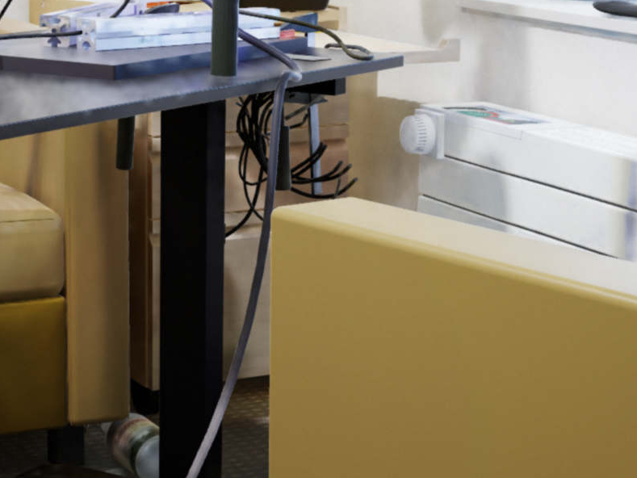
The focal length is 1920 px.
How far does the surface at (220, 299) sit from the surface at (283, 33) (cm)?
Answer: 40 cm
How far does the surface at (561, 77) sit from the surface at (112, 256) (cm)?
Answer: 77 cm
How far does the surface at (152, 456) sit from the surface at (214, 376) (cm)?
Answer: 38 cm
What's the distance to the surface at (214, 376) from the camera position (cm)?
Answer: 276 cm
How far does the camera sit from the surface at (112, 256) (cm)?
Answer: 308 cm
How far back from the lens is the surface at (561, 77) (cm)?
Answer: 298 cm
